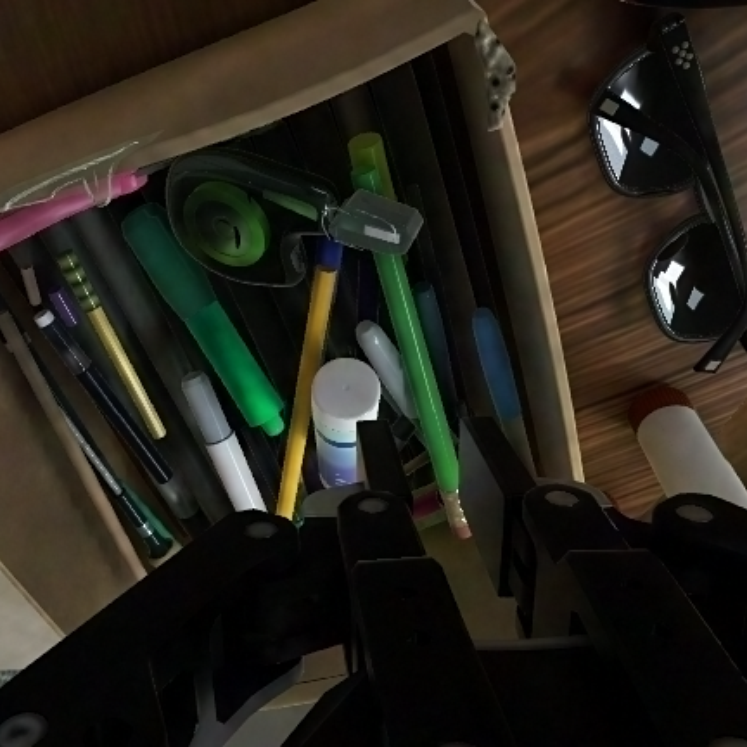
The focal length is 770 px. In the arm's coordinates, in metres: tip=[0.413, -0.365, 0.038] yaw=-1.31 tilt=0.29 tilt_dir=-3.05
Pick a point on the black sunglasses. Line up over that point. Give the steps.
Black sunglasses: at (640, 116)
Spot straight below the gripper: (394, 273)
Gap right in the picture ~ 0.085 m
Gap up in the picture ~ 0.030 m
Picture right, in the arm's axes = (cos(yaw), sin(yaw)) = (cos(-1.31), sin(-1.31)) = (0.258, -0.966)
Picture up, in the arm's axes = (-sin(yaw), cos(yaw)) = (0.966, 0.258)
Move = gap right * picture right + gap up * picture up = 0.085 * (0.258, -0.966) + 0.030 * (0.966, 0.258) = (0.051, -0.074) m
Goal = tip + move = (0.413, -0.365) + (0.051, -0.074) = (0.464, -0.439) m
Length of the move = sqrt(0.051**2 + (-0.074)**2) = 0.090 m
Lined up already (within 0.02 m)? 0.090 >= 0.02, so no
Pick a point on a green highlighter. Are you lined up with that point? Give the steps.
Green highlighter: at (213, 329)
Spot straight below the gripper: (394, 273)
Gap right in the picture ~ -0.062 m
Gap up in the picture ~ -0.027 m
Picture right, in the arm's axes = (cos(yaw), sin(yaw)) = (cos(-1.31), sin(-1.31)) = (0.258, -0.966)
Picture up, in the arm's axes = (-sin(yaw), cos(yaw)) = (0.966, 0.258)
Move = gap right * picture right + gap up * picture up = -0.062 * (0.258, -0.966) + (-0.027) * (0.966, 0.258) = (-0.042, 0.053) m
Goal = tip + move = (0.413, -0.365) + (-0.042, 0.053) = (0.371, -0.312) m
Length of the move = sqrt((-0.042)**2 + 0.053**2) = 0.068 m
Lined up (within 0.02 m)? 0.068 >= 0.02, so no
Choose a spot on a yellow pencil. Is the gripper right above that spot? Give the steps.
Yellow pencil: at (301, 419)
Spot straight below the gripper: (394, 273)
Gap right in the picture ~ -0.032 m
Gap up in the picture ~ -0.062 m
Picture right, in the arm's axes = (cos(yaw), sin(yaw)) = (cos(-1.31), sin(-1.31)) = (0.258, -0.966)
Picture up, in the arm's axes = (-sin(yaw), cos(yaw)) = (0.966, 0.258)
Move = gap right * picture right + gap up * picture up = -0.032 * (0.258, -0.966) + (-0.062) * (0.966, 0.258) = (-0.068, 0.015) m
Goal = tip + move = (0.413, -0.365) + (-0.068, 0.015) = (0.345, -0.350) m
Length of the move = sqrt((-0.068)**2 + 0.015**2) = 0.070 m
Lined up (within 0.02 m)? 0.070 >= 0.02, so no
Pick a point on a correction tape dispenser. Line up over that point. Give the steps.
Correction tape dispenser: at (261, 241)
Spot straight below the gripper: (394, 273)
Gap right in the picture ~ -0.042 m
Gap up in the picture ~ 0.009 m
Picture right, in the arm's axes = (cos(yaw), sin(yaw)) = (cos(-1.31), sin(-1.31)) = (0.258, -0.966)
Picture up, in the arm's axes = (-sin(yaw), cos(yaw)) = (0.966, 0.258)
Move = gap right * picture right + gap up * picture up = -0.042 * (0.258, -0.966) + 0.009 * (0.966, 0.258) = (-0.002, 0.043) m
Goal = tip + move = (0.413, -0.365) + (-0.002, 0.043) = (0.411, -0.322) m
Length of the move = sqrt((-0.002)**2 + 0.043**2) = 0.043 m
Lined up already (within 0.02 m)? 0.043 >= 0.02, so no
